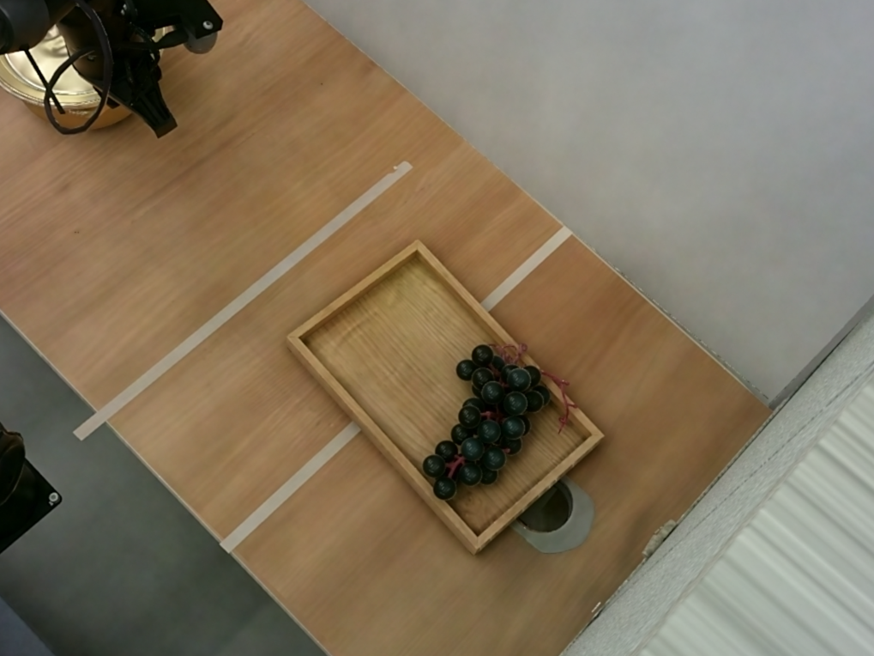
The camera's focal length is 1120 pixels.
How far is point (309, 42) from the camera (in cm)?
117.7
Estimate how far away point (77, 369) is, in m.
1.007
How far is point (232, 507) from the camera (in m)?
0.974
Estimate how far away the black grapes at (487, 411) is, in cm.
102.3
